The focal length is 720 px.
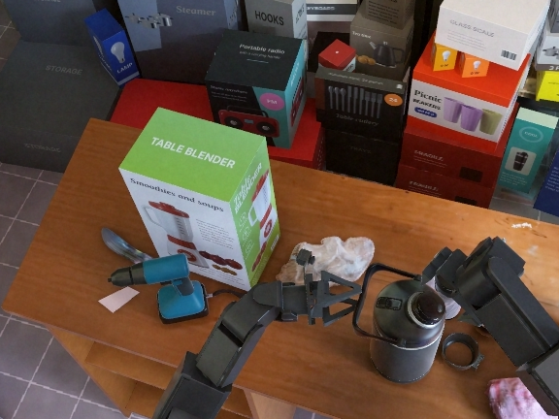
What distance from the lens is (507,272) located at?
3.549ft

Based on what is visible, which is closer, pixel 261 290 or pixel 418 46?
pixel 261 290

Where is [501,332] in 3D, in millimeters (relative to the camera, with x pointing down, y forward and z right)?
(183, 1081, 329)

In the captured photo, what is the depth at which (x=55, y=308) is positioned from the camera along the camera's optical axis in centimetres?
164.5

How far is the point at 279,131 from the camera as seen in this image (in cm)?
261.6

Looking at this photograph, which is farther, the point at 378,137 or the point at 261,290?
the point at 378,137

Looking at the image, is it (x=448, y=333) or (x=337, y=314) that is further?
(x=448, y=333)

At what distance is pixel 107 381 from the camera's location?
224.5 cm

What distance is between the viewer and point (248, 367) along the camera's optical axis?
154.1 centimetres

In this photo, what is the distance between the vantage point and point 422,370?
4.752ft

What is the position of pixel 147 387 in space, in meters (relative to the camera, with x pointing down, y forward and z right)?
(0.623, 2.483, -0.463)

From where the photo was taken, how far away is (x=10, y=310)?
165.1cm

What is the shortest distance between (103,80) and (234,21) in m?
0.666

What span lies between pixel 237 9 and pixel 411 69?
0.704 m

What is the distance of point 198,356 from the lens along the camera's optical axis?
1.383m

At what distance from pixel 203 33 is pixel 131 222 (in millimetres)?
1136

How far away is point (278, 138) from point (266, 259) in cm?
107.0
